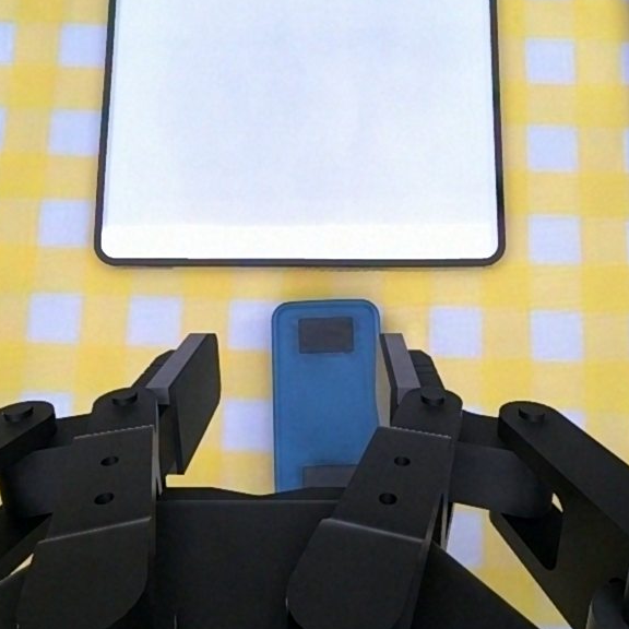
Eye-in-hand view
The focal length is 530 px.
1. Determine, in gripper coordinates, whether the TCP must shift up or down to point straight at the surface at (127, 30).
Up
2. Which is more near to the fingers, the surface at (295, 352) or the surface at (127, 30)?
The surface at (295, 352)
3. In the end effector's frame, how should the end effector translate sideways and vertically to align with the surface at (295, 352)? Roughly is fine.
Left by 1 centimetre / down by 4 centimetres
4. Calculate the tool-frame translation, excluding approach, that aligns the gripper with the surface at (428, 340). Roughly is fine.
Right by 6 centimetres / down by 4 centimetres
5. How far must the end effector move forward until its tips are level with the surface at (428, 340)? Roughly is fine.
14 centimetres
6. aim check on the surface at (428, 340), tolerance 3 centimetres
No
